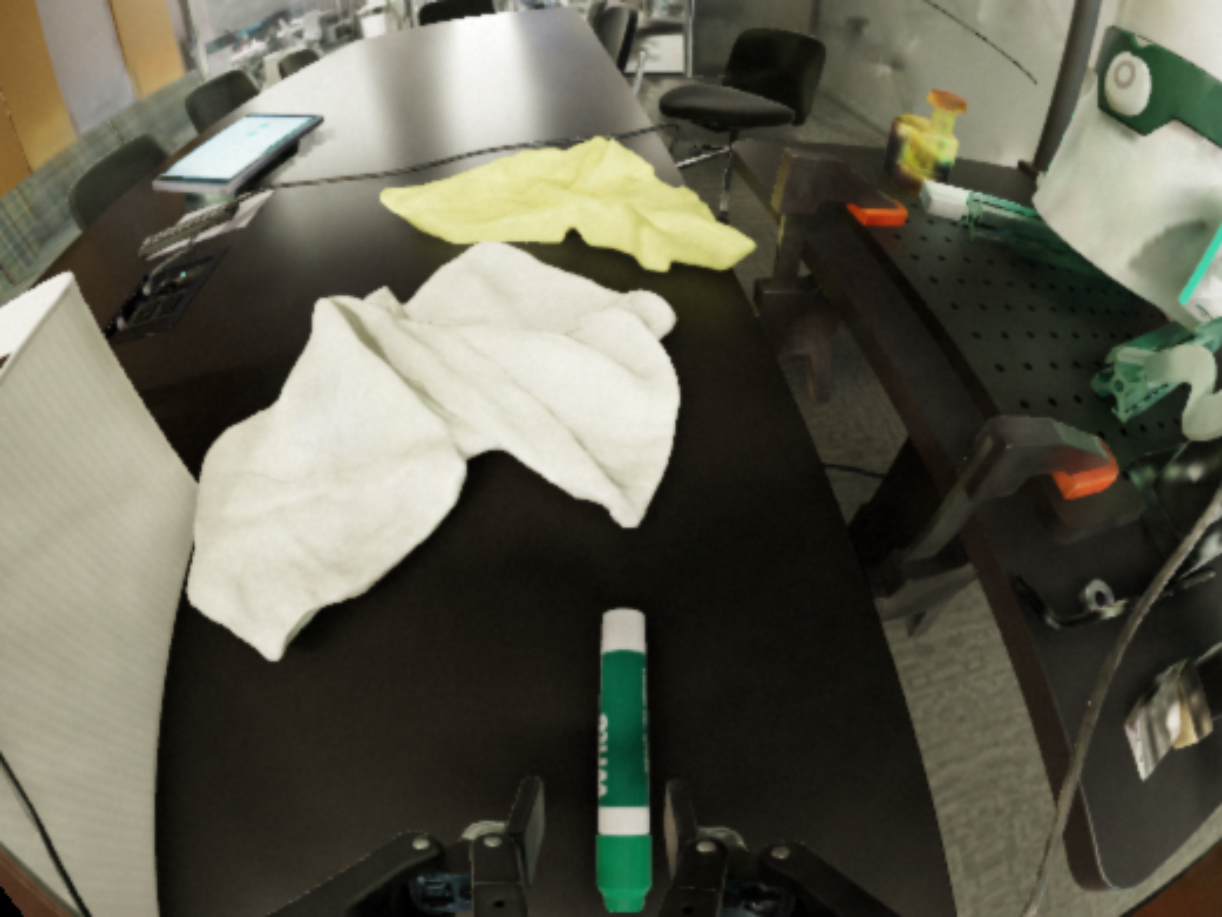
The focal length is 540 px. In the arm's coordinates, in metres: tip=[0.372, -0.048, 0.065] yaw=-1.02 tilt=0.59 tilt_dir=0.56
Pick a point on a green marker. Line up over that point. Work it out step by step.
Green marker: pixel (632, 693)
Spot straight below the gripper: (608, 801)
Gap right in the picture ≈ 0.008 m
Gap up in the picture ≈ 0.043 m
Picture right, in the arm's axes = (cos(yaw), sin(yaw)) = (cos(-1.02), sin(-1.02)) = (0.523, -0.852)
Picture up, in the arm's axes = (-sin(yaw), cos(yaw)) = (0.852, 0.523)
Move = gap right × picture right + gap up × picture up = 0.008 × (0.523, -0.852) + 0.043 × (0.852, 0.523) = (0.041, 0.016) m
Goal = tip + move = (0.372, -0.048) + (0.041, 0.016) = (0.413, -0.032) m
Length of the move = √(0.041² + 0.016²) = 0.044 m
Lined up already (within 0.02 m)? 0.044 ≥ 0.02, so no
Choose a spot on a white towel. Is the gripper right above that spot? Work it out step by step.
White towel: pixel (500, 385)
Spot straight below the gripper: (608, 801)
Gap right in the picture ≈ -0.064 m
Gap up in the picture ≈ 0.203 m
Picture right, in the arm's axes = (cos(yaw), sin(yaw)) = (cos(-1.02), sin(-1.02)) = (0.523, -0.852)
Picture up, in the arm's axes = (-sin(yaw), cos(yaw)) = (0.852, 0.523)
Move = gap right × picture right + gap up × picture up = -0.064 × (0.523, -0.852) + 0.203 × (0.852, 0.523) = (0.139, 0.161) m
Goal = tip + move = (0.372, -0.048) + (0.139, 0.161) = (0.511, 0.113) m
Length of the move = √(0.139² + 0.161²) = 0.213 m
Lined up (within 0.02 m)? 0.213 ≥ 0.02, so no
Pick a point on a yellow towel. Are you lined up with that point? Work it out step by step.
Yellow towel: pixel (615, 205)
Spot straight below the gripper: (608, 801)
Gap right in the picture ≈ -0.004 m
Gap up in the picture ≈ 0.397 m
Picture right, in the arm's axes = (cos(yaw), sin(yaw)) = (cos(-1.02), sin(-1.02)) = (0.523, -0.852)
Picture up, in the arm's axes = (-sin(yaw), cos(yaw)) = (0.852, 0.523)
Move = gap right × picture right + gap up × picture up = -0.004 × (0.523, -0.852) + 0.397 × (0.852, 0.523) = (0.336, 0.211) m
Goal = tip + move = (0.372, -0.048) + (0.336, 0.211) = (0.708, 0.163) m
Length of the move = √(0.336² + 0.211²) = 0.397 m
Lined up (within 0.02 m)? 0.397 ≥ 0.02, so no
